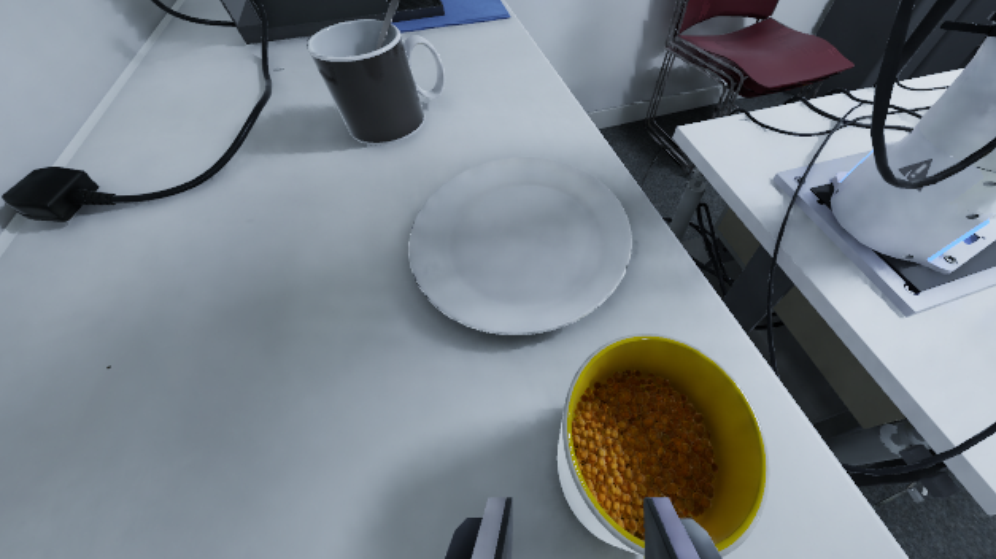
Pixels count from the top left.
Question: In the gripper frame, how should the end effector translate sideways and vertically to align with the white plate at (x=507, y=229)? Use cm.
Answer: It's 4.5 cm to the left and 9.8 cm up in the gripper's frame.

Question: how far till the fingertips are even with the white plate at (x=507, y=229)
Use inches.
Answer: Around 8.9 in to go.

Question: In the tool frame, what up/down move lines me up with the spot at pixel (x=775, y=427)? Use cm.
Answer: The up/down offset of the spot at pixel (x=775, y=427) from the tool axis, in the gripper's own frame, is 3.6 cm down.

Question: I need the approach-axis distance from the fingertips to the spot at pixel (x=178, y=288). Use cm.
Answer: Something like 19.5 cm.

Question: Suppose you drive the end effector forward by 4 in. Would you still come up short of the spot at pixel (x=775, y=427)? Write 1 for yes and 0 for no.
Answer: 1

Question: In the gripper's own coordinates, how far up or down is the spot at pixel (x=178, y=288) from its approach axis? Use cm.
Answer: For the arm to point straight at the spot at pixel (x=178, y=288), its up/down shift in the gripper's own frame is 4.8 cm up.

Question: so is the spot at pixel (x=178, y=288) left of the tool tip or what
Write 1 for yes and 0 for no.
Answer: 1

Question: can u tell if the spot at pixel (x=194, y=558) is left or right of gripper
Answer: Confirmed: left.

